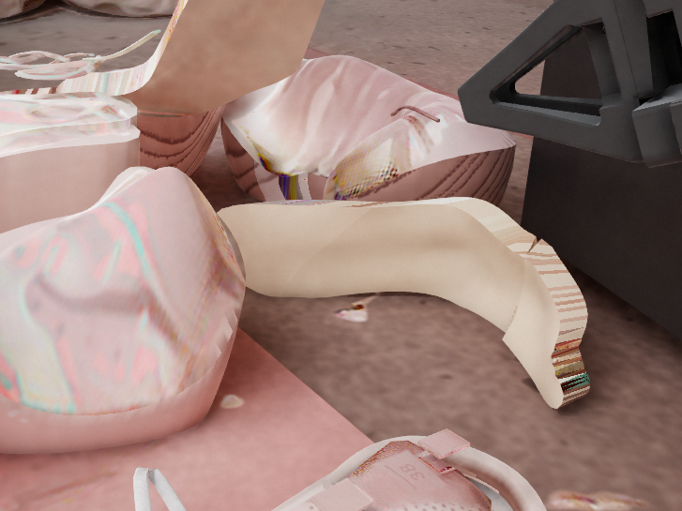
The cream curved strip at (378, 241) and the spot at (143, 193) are 0.23 meters apart.
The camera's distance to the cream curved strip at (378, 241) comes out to 0.63 meters.
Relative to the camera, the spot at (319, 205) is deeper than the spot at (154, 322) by 0.16 meters.
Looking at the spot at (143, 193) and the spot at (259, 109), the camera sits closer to the spot at (143, 193).
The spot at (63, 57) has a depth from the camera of 0.61 meters.
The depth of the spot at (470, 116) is 0.33 meters.
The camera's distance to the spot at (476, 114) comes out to 0.33 meters.
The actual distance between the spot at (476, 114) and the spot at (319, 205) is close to 0.30 meters.
